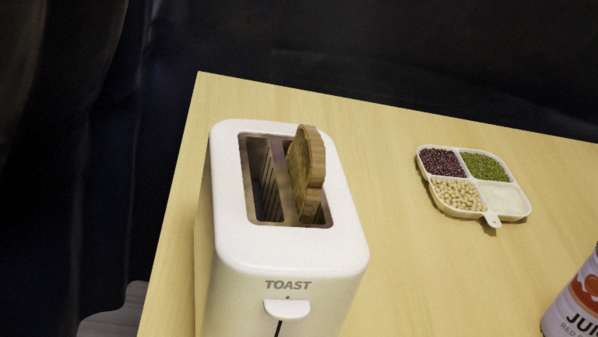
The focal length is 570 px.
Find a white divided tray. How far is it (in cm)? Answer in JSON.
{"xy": [485, 191], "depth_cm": 89.2}
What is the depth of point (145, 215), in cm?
138.7
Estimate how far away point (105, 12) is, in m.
0.831
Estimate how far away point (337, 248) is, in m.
0.503
